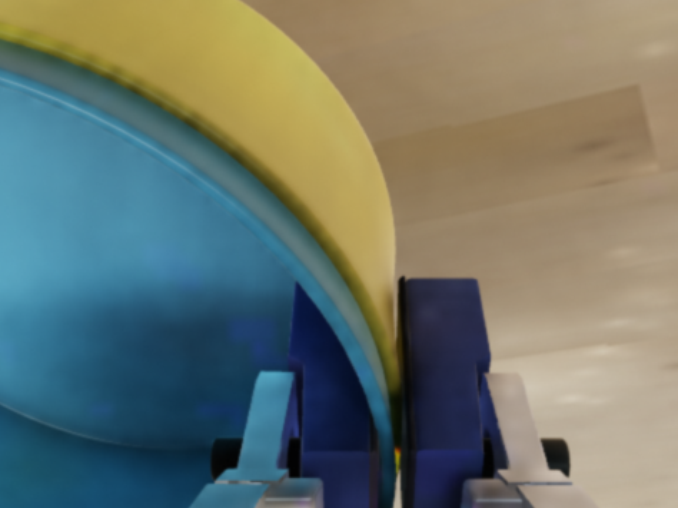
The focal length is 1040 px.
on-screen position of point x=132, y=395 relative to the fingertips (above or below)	below
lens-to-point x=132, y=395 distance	19.8cm
